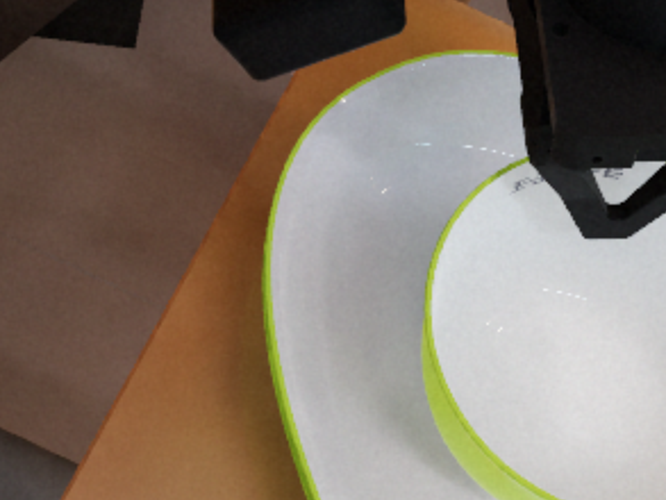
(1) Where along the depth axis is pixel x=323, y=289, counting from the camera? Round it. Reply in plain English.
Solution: About 0.46 m from the camera.
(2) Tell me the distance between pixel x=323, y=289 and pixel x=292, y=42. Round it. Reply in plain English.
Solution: Somewhere around 0.13 m.
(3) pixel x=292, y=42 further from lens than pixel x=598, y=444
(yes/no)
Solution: No
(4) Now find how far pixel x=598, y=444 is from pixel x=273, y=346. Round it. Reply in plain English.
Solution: Just about 0.11 m.
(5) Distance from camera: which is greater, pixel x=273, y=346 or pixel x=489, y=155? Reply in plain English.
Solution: Pixel x=489, y=155 is further away.
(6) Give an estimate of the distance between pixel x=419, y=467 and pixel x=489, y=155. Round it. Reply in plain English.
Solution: Straight line: 0.11 m.
